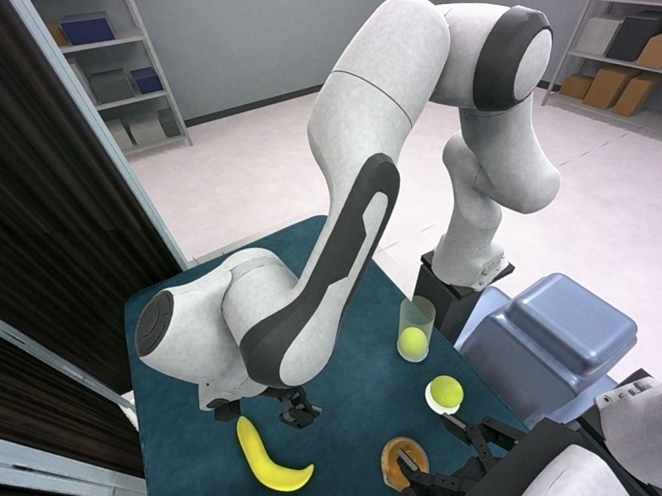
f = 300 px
| the tennis ball located at (451, 396) / the transparent canister located at (418, 337) distance | 0.127 m. |
| lens-to-pixel (391, 363) distance | 0.717 m. |
| sensor-to-pixel (249, 249) distance | 0.375 m. |
| which farther the tennis ball located at (451, 396) or pixel (360, 371) | Pixel (360, 371). |
